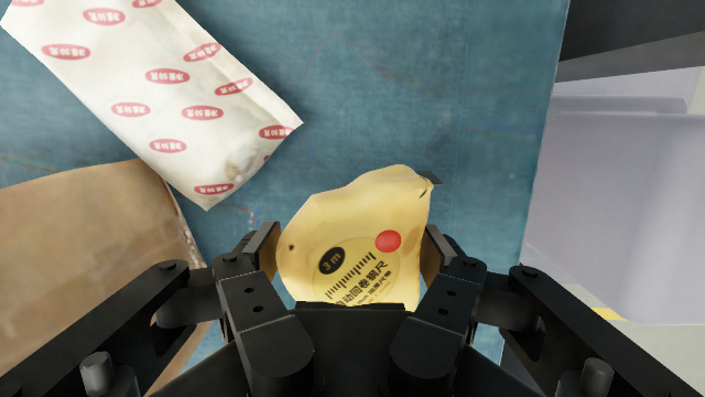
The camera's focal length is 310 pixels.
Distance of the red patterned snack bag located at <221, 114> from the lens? 18.8 cm
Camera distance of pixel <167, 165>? 19.6 cm
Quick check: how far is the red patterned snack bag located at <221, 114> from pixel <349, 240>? 12.2 cm
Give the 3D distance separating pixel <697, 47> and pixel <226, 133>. 38.6 cm
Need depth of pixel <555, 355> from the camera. 8.2 cm
